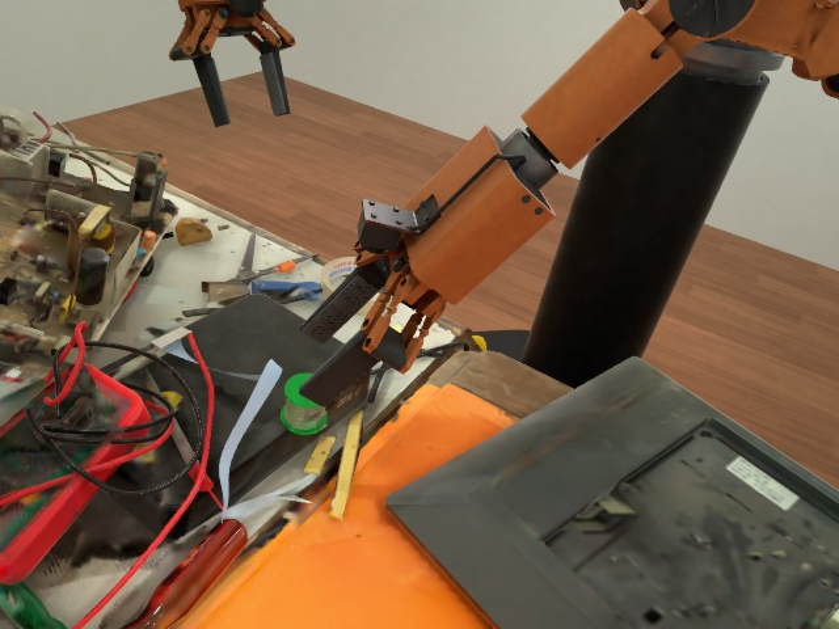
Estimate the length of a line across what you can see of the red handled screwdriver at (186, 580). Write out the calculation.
Real size ≈ 2.4 cm
Edges: (173, 569), (203, 595)
Apparent size = sqrt((203 - 173)^2 + (595 - 569)^2) = 40 px
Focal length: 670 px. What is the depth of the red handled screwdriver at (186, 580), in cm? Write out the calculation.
Distance = focal length * real size / apparent size = 670 * 2.4 / 40 = 40.2 cm
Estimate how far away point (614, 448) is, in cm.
52.3
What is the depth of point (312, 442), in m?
0.53
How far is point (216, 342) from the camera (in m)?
0.55
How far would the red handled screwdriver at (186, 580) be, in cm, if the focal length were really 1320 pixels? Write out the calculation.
Distance = focal length * real size / apparent size = 1320 * 2.4 / 40 = 79.2 cm
